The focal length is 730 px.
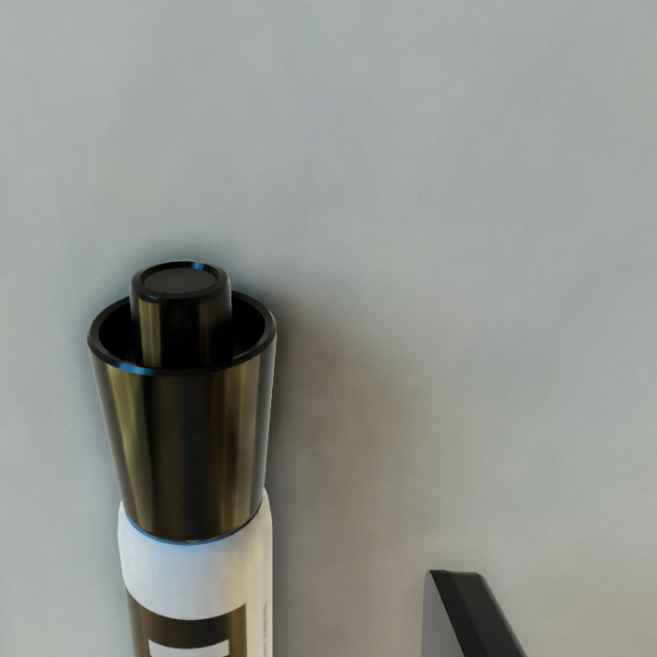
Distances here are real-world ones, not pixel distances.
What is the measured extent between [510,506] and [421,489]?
13mm

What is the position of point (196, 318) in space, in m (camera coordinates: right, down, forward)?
(-0.013, -0.001, 0.070)

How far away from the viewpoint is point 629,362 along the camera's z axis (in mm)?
93

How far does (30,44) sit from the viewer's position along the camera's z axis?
0.233 ft

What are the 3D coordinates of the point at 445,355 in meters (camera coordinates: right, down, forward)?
(0.014, 0.003, 0.091)

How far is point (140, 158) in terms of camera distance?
0.077m

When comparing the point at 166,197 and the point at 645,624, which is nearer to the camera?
the point at 166,197

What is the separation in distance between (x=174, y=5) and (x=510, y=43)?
0.034m

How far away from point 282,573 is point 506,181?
2.48 inches

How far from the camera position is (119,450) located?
0.245 feet

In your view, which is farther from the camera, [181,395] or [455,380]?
[455,380]

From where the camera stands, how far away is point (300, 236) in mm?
83

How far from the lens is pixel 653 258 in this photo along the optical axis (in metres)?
0.087

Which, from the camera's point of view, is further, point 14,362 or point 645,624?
point 645,624

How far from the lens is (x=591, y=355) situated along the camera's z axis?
9.2cm

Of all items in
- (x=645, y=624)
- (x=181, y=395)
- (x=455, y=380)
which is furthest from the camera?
(x=645, y=624)

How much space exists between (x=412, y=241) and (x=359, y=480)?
0.035 metres

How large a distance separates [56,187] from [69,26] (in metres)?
0.017

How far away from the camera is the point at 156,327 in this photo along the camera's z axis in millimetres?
70

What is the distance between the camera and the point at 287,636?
0.113 metres

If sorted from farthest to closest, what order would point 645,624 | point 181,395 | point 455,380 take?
point 645,624, point 455,380, point 181,395

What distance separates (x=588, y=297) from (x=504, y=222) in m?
0.015

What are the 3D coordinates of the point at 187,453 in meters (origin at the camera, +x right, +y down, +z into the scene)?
(-0.014, 0.012, 0.072)
